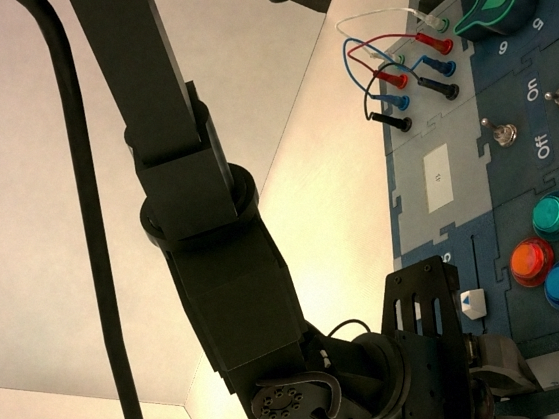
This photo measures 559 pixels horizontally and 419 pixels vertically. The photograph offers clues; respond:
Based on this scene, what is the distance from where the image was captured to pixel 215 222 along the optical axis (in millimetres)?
257

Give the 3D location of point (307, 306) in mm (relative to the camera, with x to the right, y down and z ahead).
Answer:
(33, 116, 874)

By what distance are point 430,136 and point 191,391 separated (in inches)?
25.11

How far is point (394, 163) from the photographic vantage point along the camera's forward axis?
64.0 centimetres

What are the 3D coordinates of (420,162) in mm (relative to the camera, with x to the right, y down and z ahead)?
(117, -39, 610)

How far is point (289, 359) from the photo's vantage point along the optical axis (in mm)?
321

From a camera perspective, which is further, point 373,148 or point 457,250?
point 373,148

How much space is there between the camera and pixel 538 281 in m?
0.474

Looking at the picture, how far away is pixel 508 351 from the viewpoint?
43.2cm

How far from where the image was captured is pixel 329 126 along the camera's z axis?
3.080 ft

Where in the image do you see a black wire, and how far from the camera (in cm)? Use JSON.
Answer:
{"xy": [365, 105], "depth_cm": 58.3}

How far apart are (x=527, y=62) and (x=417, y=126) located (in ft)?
0.383

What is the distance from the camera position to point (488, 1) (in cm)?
55.3

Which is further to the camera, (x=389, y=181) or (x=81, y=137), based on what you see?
(x=389, y=181)

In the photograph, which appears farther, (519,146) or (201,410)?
(201,410)

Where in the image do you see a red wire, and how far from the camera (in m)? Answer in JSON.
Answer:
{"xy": [397, 35], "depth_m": 0.599}

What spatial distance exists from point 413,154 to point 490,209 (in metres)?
0.109

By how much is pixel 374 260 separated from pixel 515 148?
0.937 feet

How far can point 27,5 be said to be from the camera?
0.215 meters
